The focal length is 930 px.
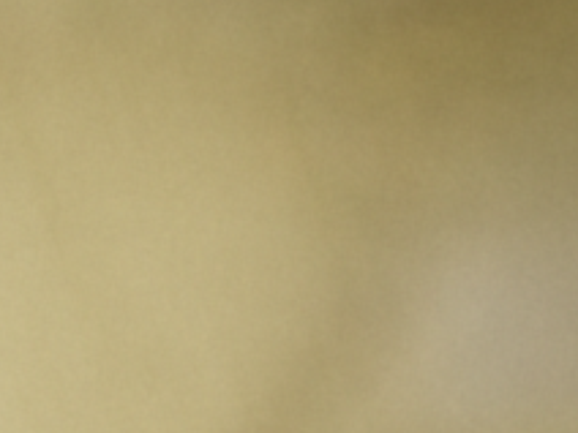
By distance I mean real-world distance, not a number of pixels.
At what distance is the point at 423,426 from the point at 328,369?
1.4cm

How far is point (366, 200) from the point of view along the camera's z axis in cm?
11.1

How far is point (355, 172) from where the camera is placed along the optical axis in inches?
4.36

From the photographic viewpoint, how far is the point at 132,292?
0.135 metres

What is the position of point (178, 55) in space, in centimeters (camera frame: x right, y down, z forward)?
(-1.4, -2.0, 11.9)

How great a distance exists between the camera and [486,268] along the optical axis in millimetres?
105

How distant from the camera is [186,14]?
0.117 m

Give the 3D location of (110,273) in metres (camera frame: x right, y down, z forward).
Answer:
(-0.026, 0.008, 0.136)

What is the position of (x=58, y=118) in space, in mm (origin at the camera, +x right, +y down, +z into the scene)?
(-32, -13, 133)

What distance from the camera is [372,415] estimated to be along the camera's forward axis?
0.120m

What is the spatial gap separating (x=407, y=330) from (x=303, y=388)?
19 millimetres

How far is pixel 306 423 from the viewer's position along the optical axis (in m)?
0.126

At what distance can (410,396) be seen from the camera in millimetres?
116

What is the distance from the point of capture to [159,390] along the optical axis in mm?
138
